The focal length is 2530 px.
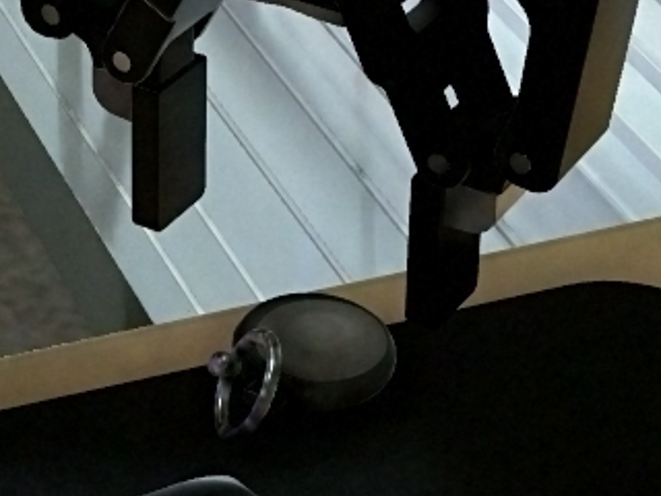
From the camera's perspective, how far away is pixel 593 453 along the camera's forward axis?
0.553m

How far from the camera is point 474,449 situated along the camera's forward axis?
1.815ft

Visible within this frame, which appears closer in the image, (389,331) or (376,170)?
(389,331)

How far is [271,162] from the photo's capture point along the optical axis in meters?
1.292

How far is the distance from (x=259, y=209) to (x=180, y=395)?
76.1 centimetres

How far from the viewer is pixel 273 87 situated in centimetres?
126.7

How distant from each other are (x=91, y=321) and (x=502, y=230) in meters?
0.892

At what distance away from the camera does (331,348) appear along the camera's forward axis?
56.6 centimetres

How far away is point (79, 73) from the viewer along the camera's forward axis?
5.273 feet

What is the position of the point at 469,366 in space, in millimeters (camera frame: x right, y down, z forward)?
(32, 27, 579)

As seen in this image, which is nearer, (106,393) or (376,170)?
(106,393)

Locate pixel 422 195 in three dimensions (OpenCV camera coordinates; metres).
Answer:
(0.019, -0.011, 0.526)

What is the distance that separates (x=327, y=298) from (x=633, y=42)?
45.3 cm

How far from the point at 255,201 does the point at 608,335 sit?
74.7 centimetres

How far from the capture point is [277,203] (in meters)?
1.295

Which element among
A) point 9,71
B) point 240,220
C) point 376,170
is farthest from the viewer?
point 9,71

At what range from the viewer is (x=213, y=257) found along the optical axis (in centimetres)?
141.6

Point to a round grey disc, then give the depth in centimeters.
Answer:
(360, 354), 56.6 centimeters
